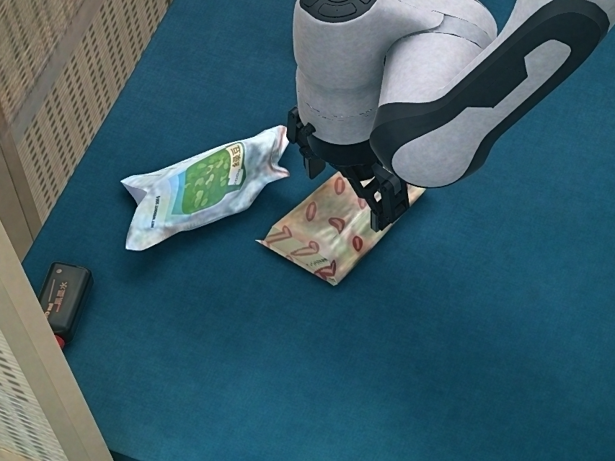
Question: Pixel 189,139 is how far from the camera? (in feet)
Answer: 6.1 feet.

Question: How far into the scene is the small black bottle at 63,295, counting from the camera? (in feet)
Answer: 5.7 feet.

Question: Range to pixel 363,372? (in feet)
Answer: 5.6 feet.

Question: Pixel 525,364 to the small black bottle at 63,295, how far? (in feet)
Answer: 1.5 feet.

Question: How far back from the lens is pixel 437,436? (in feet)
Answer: 5.5 feet.

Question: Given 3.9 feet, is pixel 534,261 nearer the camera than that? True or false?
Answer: False.

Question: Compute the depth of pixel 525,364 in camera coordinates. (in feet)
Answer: 5.6 feet.

